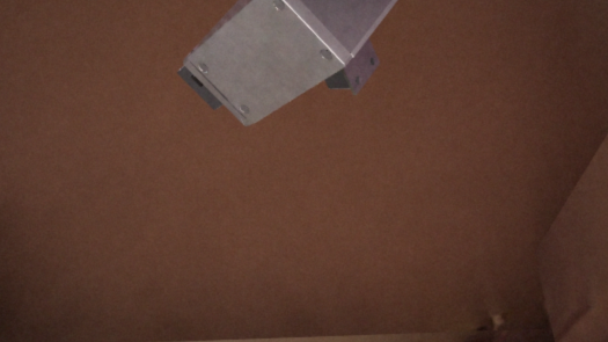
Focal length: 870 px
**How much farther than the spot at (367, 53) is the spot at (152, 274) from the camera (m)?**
1.11

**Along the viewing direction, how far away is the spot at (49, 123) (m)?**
1.74

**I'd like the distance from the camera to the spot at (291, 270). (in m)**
1.59

